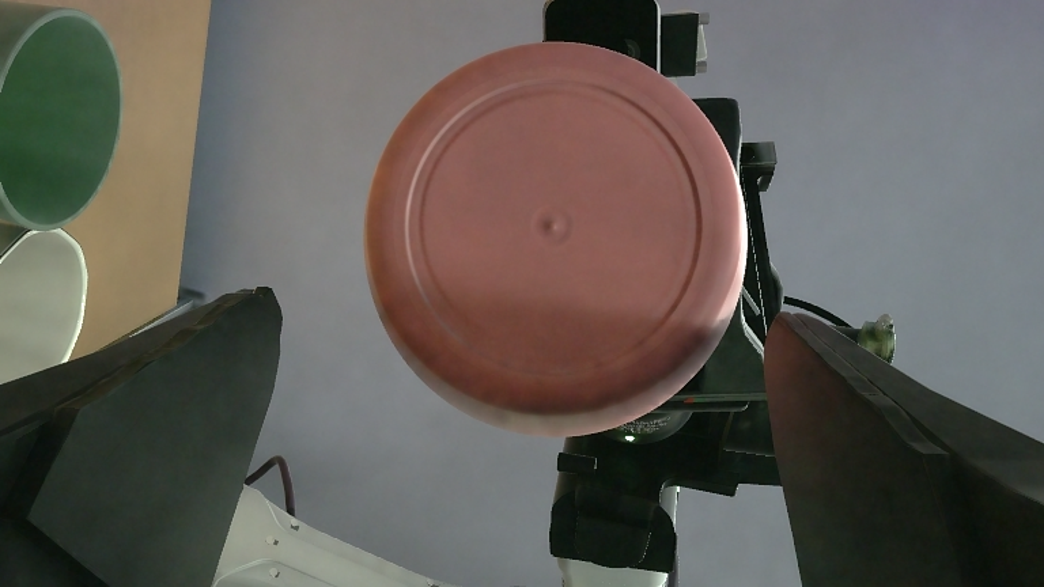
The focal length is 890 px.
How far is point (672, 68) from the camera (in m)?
0.334
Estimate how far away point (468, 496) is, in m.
0.888
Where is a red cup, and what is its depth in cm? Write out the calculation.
Location: (625, 241)
Opposite edges: (555, 42), (555, 437)
Size in pixels = 437 − 42 = 395 px
True size ≈ 5.8 cm
Depth = focal length × true size / size in pixels = 890 × 5.8 / 395 = 13.1 cm
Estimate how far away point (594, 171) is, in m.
0.125
